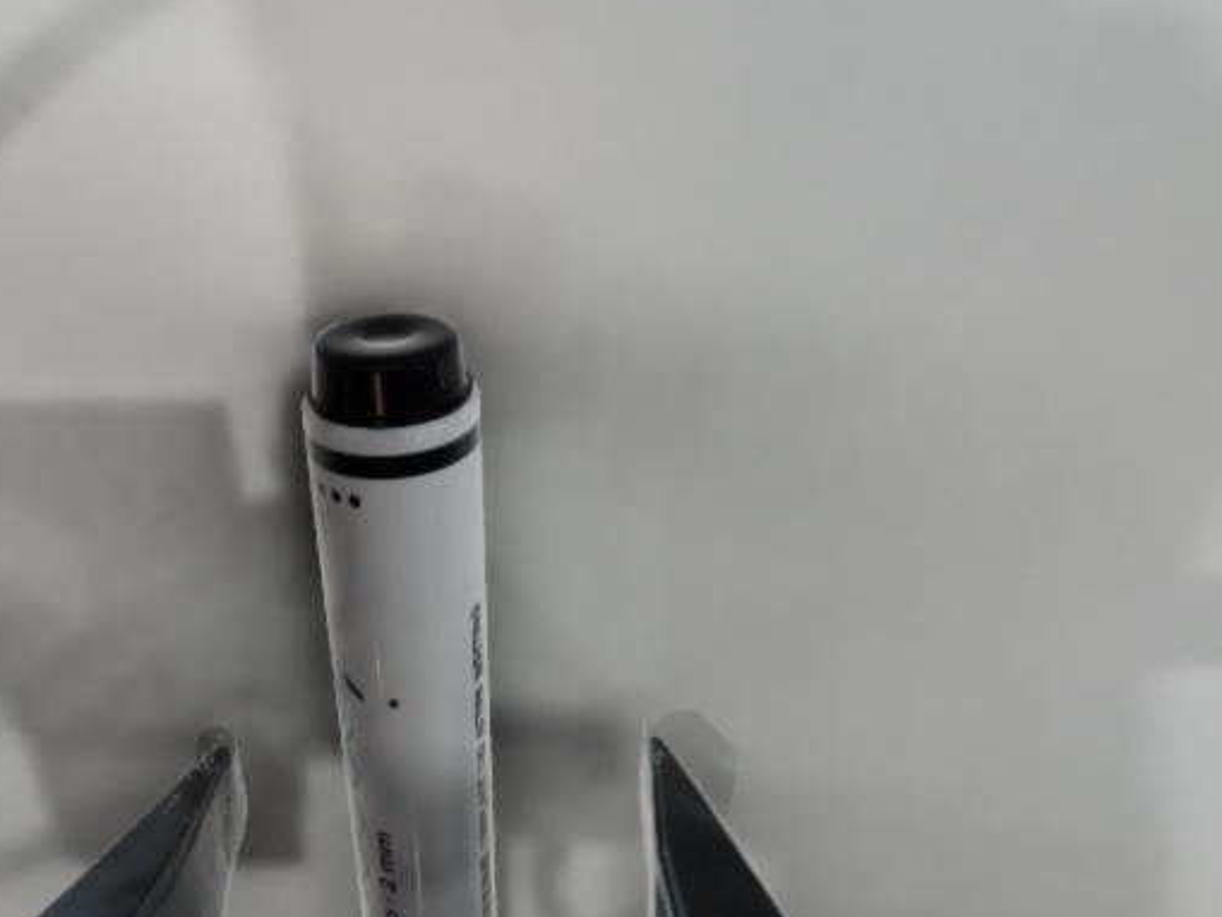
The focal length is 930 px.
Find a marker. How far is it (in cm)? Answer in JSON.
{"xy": [406, 774], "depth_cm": 8.8}
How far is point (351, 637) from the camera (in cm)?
8.4
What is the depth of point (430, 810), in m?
0.090
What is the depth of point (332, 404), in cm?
7.6
